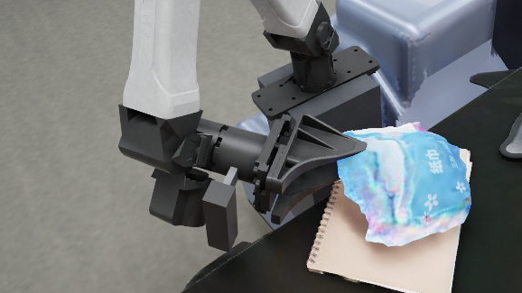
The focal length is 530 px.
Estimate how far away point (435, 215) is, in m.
0.54
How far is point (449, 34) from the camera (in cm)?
86.2
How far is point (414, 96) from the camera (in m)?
0.91
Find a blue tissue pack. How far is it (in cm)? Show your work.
Pixel: (429, 196)
Edges: (344, 192), (465, 176)
Size in the image = √((465 − 344)² + (192 − 176)²) = 122 px
True size ≈ 12.9 cm
Depth = focal length × true size / size in the image = 530 × 12.9 / 122 = 56.0 cm
